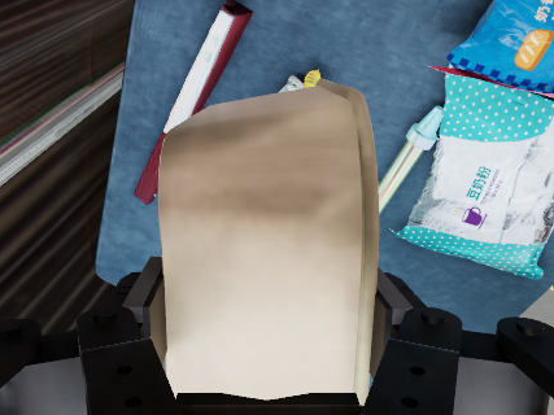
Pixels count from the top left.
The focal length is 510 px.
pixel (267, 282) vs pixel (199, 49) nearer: pixel (267, 282)
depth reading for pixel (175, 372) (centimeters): 14.3
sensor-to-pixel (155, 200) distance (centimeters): 75.3
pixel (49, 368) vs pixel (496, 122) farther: pixel (496, 122)
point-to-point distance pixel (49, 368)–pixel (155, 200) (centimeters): 66.6
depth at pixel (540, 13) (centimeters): 42.8
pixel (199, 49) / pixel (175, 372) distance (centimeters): 51.4
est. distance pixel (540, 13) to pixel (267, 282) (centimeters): 40.7
